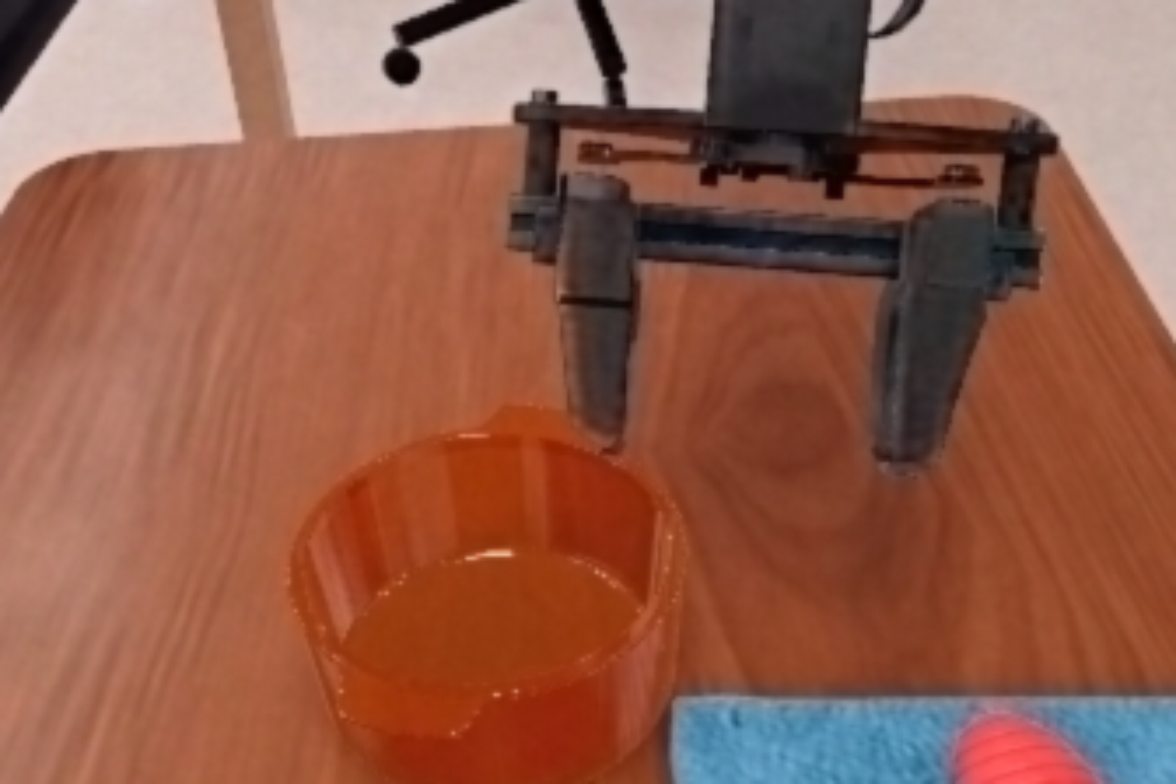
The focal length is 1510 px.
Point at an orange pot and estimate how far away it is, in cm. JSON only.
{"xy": [554, 600], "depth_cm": 36.5}
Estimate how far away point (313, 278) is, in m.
0.502
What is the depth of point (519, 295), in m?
0.481
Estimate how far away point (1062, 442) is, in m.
0.398
